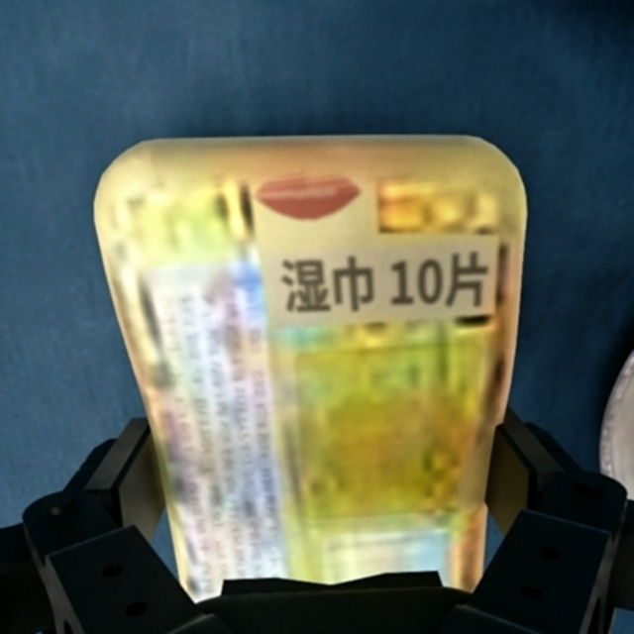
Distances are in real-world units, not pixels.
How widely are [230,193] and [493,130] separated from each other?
0.243 ft

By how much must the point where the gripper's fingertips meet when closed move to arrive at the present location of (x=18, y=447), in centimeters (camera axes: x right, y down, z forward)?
(-9.4, 0.9, 3.5)

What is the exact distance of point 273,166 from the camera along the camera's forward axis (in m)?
0.105

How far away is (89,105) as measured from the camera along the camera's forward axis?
0.141m

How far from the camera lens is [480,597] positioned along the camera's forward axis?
0.071m

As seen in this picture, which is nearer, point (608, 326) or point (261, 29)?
point (261, 29)

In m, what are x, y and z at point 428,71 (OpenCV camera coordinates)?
(0.026, -0.057, 0.139)

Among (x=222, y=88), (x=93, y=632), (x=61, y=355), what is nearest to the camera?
(x=93, y=632)

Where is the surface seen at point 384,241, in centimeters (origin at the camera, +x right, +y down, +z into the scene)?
(1.2, -1.4, 11.1)

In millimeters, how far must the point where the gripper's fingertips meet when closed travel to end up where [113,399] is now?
68

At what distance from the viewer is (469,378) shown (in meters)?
0.125

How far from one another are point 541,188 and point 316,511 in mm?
97

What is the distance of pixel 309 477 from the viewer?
0.136m

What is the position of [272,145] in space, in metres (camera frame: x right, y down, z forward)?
(-0.008, -0.031, 0.109)

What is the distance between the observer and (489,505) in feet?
0.455

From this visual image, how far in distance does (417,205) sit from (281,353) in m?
0.039

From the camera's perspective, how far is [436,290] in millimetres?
116

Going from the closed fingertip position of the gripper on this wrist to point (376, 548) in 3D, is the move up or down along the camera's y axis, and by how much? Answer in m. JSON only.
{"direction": "down", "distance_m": 0.025}

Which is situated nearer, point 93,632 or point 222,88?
point 93,632

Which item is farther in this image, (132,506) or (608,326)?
(608,326)

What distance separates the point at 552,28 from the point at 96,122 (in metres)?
0.107

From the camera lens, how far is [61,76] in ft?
0.452

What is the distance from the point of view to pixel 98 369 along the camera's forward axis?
0.573 ft

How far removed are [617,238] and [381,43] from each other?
80 mm

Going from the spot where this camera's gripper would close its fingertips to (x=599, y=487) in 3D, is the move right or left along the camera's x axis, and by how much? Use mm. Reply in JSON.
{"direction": "right", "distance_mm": 47}

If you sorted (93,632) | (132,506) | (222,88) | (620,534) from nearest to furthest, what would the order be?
(93,632) → (620,534) → (132,506) → (222,88)

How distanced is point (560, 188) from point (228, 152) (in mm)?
90
